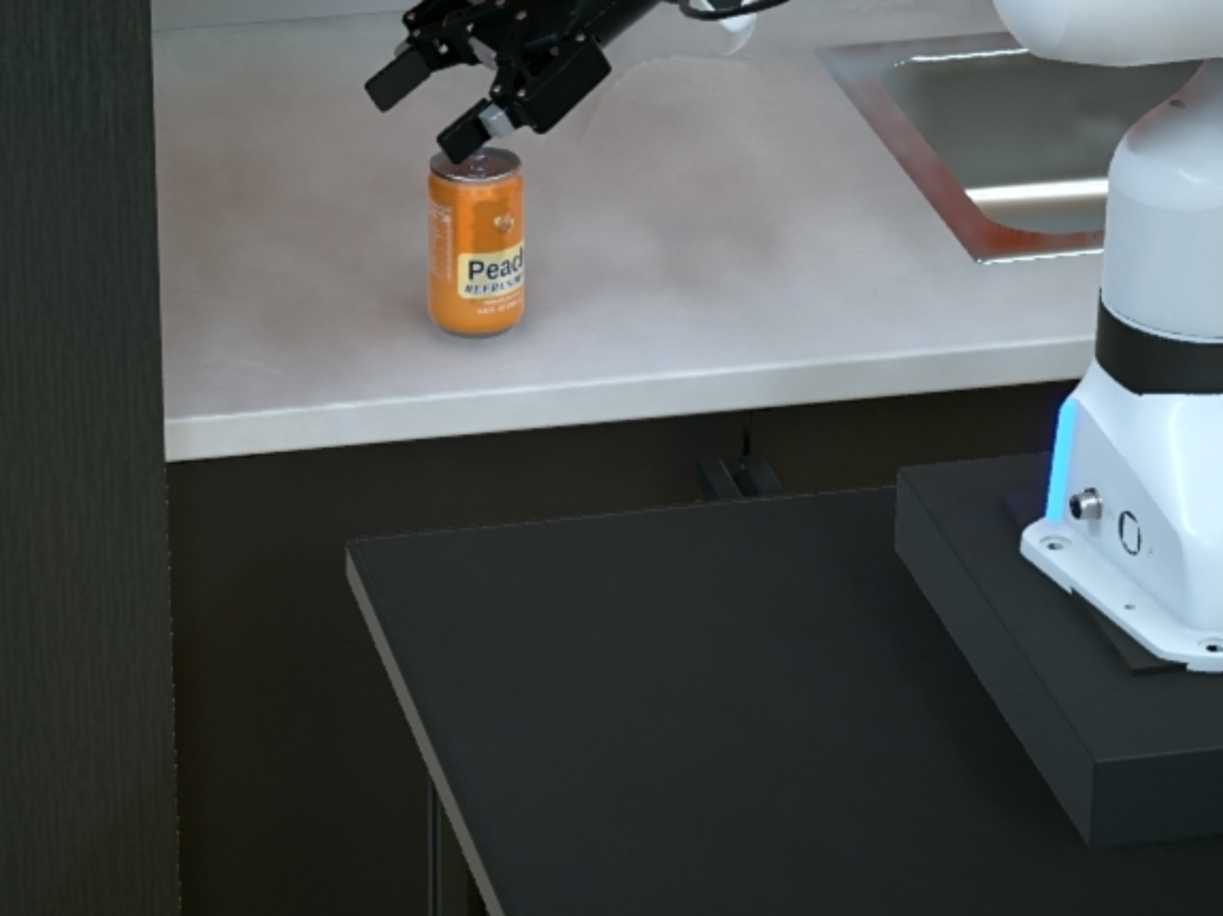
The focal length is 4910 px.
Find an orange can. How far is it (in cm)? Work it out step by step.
Location: (491, 286)
Endpoints: (428, 241), (523, 241)
Size in pixels = 523 - 428 = 95 px
Real size ≈ 5.5 cm
Depth = focal length × real size / size in pixels = 4910 × 5.5 / 95 = 284.3 cm
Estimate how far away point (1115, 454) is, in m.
2.54
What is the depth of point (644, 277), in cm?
293.9
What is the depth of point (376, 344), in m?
2.86
